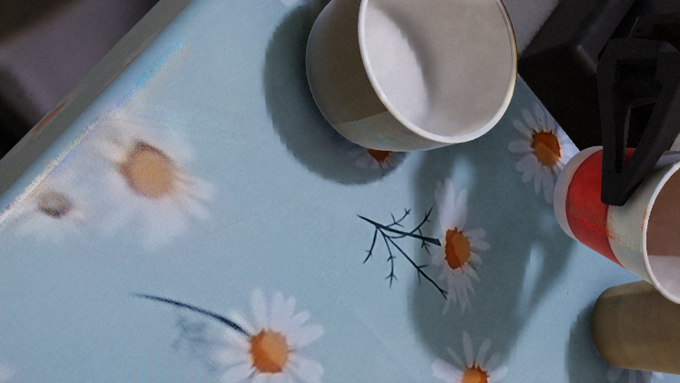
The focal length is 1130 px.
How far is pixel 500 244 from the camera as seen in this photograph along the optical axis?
2.226 feet

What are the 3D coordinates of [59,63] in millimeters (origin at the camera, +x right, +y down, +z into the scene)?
(-266, -121, 1075)

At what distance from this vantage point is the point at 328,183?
616 millimetres

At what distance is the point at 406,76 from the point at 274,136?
9.7 centimetres

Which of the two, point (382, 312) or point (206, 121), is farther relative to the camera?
point (382, 312)

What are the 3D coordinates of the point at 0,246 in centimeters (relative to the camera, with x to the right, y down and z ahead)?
(-15.4, 2.5, 51.3)

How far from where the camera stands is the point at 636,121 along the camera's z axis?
109.9cm

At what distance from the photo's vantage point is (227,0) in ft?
1.957

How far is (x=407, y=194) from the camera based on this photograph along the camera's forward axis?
64.5cm

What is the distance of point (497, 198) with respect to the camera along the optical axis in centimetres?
68.2

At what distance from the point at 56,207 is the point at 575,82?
681 mm

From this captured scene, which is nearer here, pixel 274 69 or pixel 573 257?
pixel 274 69

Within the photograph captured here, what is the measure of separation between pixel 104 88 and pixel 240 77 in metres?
0.072

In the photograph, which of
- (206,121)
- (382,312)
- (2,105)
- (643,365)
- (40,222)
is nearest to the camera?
(40,222)

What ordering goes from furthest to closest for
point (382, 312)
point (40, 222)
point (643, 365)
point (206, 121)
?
point (643, 365)
point (382, 312)
point (206, 121)
point (40, 222)

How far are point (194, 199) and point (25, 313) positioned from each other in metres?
0.103

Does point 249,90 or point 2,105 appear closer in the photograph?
point 249,90

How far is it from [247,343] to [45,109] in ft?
1.829

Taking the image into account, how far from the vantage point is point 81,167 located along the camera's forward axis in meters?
0.538

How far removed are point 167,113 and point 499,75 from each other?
18.2cm

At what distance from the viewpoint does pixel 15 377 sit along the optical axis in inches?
20.04

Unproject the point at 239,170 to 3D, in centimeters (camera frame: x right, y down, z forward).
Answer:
(-5.2, -1.1, 58.6)

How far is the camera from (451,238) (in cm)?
65.8
